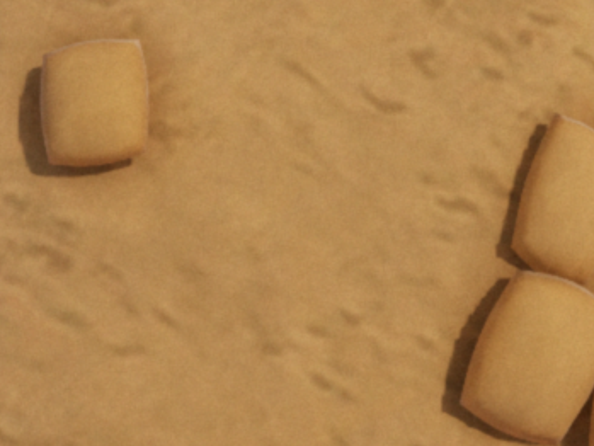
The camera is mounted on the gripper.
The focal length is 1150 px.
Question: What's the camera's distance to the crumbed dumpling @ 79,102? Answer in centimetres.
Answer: 25.5 centimetres

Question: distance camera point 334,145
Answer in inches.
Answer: 10.6 inches

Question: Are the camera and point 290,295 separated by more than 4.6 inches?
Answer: yep

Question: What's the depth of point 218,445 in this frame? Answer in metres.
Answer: 0.259 metres

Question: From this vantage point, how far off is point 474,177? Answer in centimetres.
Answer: 26.7 centimetres

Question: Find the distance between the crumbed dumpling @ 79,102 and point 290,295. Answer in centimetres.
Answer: 6.5 centimetres

